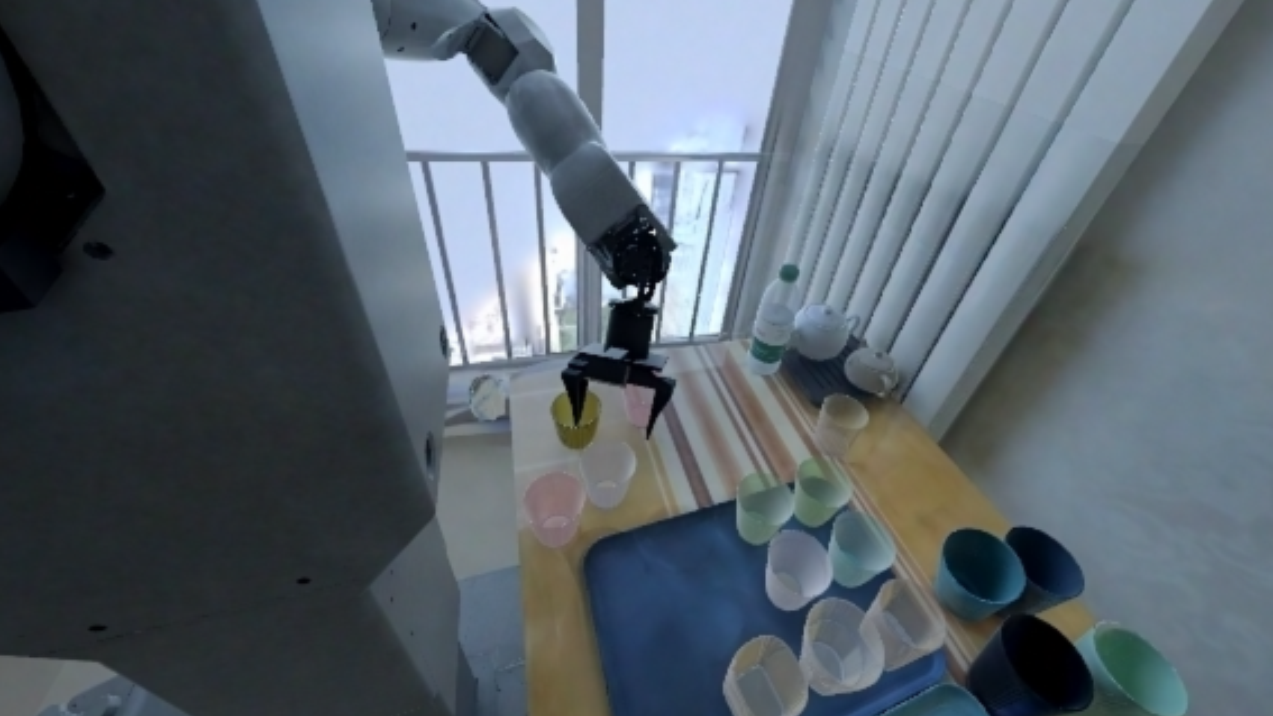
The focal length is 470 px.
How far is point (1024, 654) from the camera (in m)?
0.507
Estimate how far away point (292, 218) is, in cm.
18.4
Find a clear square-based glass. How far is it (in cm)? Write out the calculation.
Pixel: (766, 692)
Opposite edges: (727, 703), (801, 666)
Size in the image = sqrt((801 - 727)^2 + (703 - 666)^2) = 83 px
Actual size ≈ 8.5 cm
Distance from the camera = focal length * actual size / size in the image = 470 * 8.5 / 83 = 48.1 cm
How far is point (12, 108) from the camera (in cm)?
14.0
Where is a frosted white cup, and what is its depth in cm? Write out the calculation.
Pixel: (598, 463)
Opposite edges: (607, 440), (607, 508)
Size in the image = 508 - 440 = 68 px
Actual size ≈ 8.7 cm
Distance from the camera = focal length * actual size / size in the image = 470 * 8.7 / 68 = 60.1 cm
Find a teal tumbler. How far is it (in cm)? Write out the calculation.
Pixel: (977, 553)
Opposite edges: (936, 594), (1012, 549)
Size in the image = sqrt((1012 - 936)^2 + (594 - 549)^2) = 88 px
Actual size ≈ 10.9 cm
Distance from the camera = focal length * actual size / size in the image = 470 * 10.9 / 88 = 58.2 cm
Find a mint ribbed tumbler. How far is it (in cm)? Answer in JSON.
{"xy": [1114, 652], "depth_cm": 50.2}
